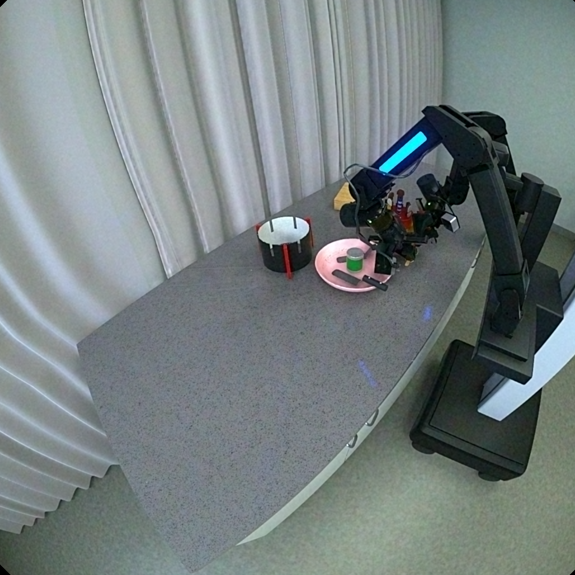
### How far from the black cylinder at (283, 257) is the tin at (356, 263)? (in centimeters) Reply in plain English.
The 3D distance between the tin at (356, 263) and the black cylinder at (283, 257) comes to 20.3 cm.

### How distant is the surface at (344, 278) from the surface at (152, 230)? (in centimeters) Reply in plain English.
The distance separating the surface at (152, 230) and the surface at (344, 278) is roughly 62.0 cm.

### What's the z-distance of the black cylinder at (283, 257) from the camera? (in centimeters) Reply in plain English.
The black cylinder at (283, 257) has a depth from the camera of 76.8 cm.

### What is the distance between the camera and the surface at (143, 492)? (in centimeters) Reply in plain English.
Looking through the camera, the surface at (143, 492) is about 39.6 cm away.

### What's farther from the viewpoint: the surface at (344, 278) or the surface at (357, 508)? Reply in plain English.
Of the surface at (344, 278) and the surface at (357, 508), the more distant from the viewpoint is the surface at (357, 508).

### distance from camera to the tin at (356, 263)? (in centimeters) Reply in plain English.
The depth of the tin at (356, 263) is 74.4 cm.

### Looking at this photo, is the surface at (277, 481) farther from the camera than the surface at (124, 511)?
no

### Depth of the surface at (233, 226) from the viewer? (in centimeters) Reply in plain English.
The distance between the camera and the surface at (233, 226) comes out to 105.1 cm.

